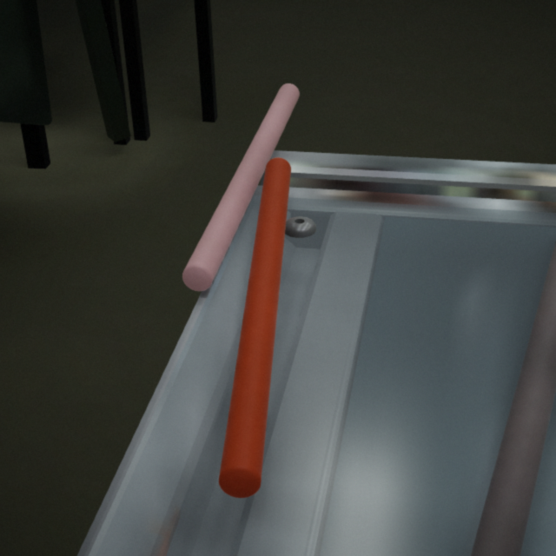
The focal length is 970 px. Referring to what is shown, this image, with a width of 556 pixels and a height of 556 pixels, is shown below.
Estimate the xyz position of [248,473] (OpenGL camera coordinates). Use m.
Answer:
(-0.006, -0.036, -0.180)

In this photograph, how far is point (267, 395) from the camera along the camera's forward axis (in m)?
0.20

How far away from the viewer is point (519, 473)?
177 mm

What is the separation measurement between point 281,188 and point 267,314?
66mm

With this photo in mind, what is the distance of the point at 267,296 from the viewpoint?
0.758 ft

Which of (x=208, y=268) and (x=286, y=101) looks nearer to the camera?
(x=208, y=268)

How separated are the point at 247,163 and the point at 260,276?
0.07 meters

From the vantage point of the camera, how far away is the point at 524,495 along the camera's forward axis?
173mm

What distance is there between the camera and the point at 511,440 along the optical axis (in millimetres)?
185

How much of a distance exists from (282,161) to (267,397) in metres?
0.11

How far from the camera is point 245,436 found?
0.615ft

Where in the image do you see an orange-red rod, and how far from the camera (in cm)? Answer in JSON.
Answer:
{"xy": [247, 374], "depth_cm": 20.4}

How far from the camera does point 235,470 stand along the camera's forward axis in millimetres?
180

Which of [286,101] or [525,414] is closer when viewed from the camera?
[525,414]

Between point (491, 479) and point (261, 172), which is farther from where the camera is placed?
point (261, 172)

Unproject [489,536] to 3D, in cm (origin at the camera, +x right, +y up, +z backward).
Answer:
(3.6, -4.4, -16.4)

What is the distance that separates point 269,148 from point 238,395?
0.14m

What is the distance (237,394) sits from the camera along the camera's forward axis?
0.655ft
